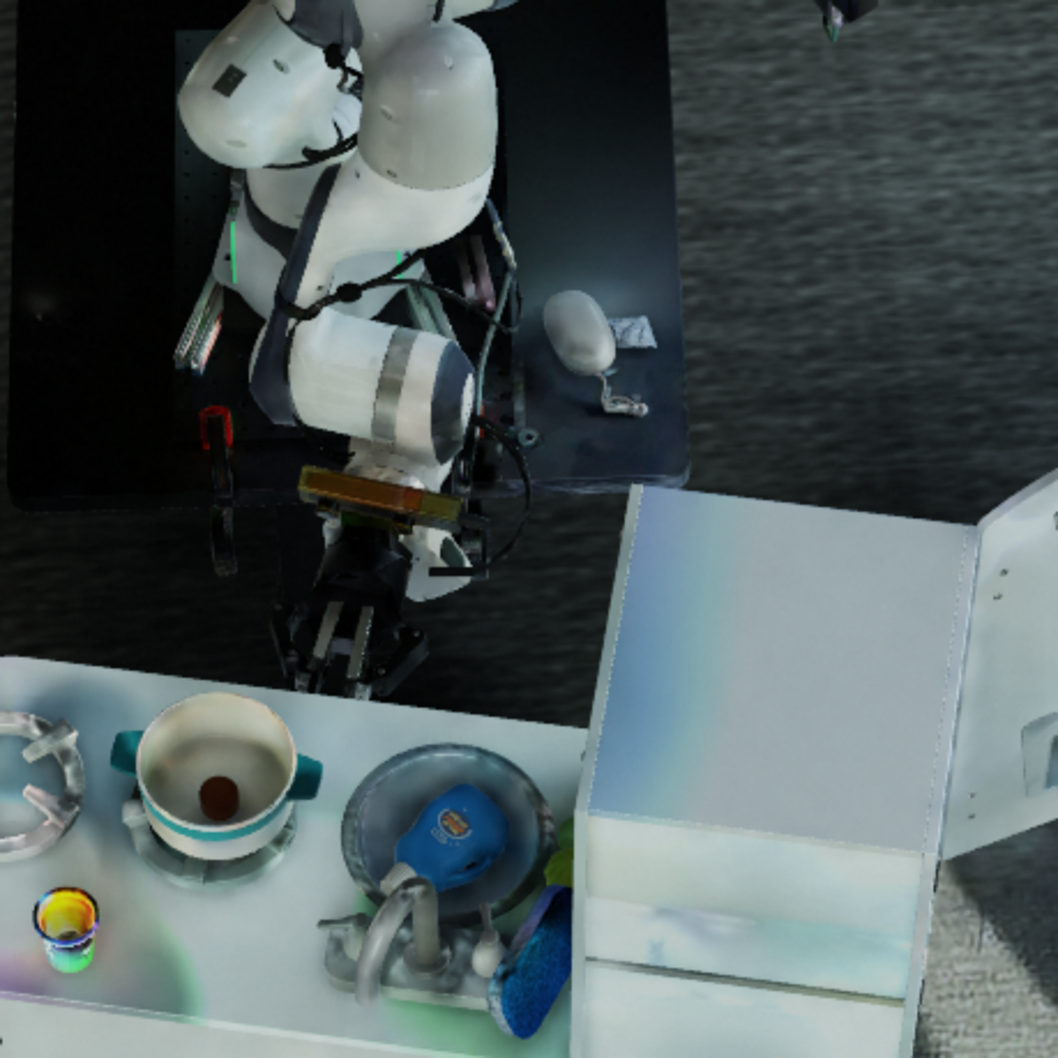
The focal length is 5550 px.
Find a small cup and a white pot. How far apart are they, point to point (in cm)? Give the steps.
Small cup: pixel (72, 934), depth: about 430.6 cm
White pot: pixel (273, 764), depth: about 434.8 cm
Gap in the image plane: about 20.4 cm
Depth gap = 434.8 - 430.6 = 4.2 cm
Distance = sqrt(gap in the image plane^2 + depth gap^2) = sqrt(20.4^2 + 4.2^2) = 20.8 cm
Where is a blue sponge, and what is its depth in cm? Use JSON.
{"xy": [542, 962], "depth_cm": 423.2}
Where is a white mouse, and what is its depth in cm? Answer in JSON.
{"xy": [582, 319], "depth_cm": 491.8}
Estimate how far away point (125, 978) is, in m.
4.287
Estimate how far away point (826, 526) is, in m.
4.034
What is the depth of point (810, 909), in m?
3.991
